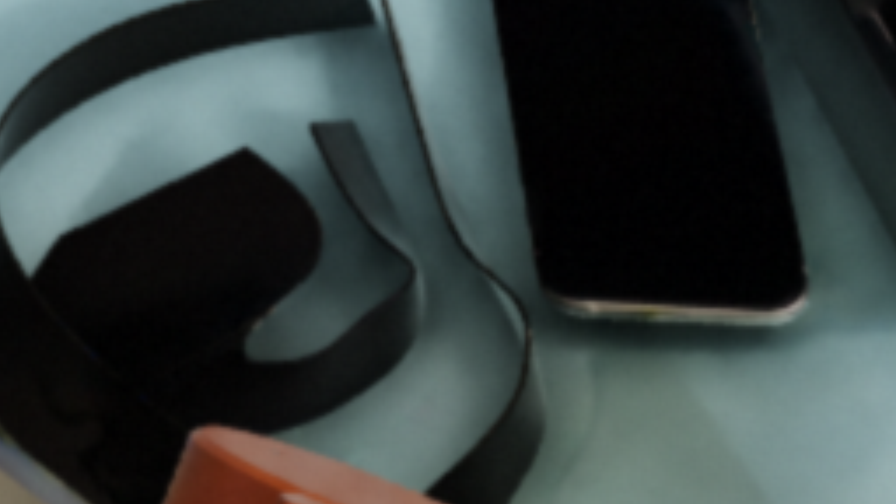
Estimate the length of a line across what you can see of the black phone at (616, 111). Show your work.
Physical span ≈ 7.7 cm
Edges: (511, 129), (769, 86)
Apparent span = √((769 − 511)² + (129 − 86)²) = 262 px
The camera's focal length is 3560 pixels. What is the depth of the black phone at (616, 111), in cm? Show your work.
Distance from the camera = focal length × physical span ÷ apparent span = 3560 × 7.7 ÷ 262 = 104.6 cm
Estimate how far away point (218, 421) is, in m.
1.023
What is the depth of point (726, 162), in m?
1.038
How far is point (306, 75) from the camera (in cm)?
108.9
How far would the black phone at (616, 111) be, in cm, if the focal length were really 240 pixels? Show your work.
Distance from the camera = focal length × physical span ÷ apparent span = 240 × 7.7 ÷ 262 = 7.1 cm
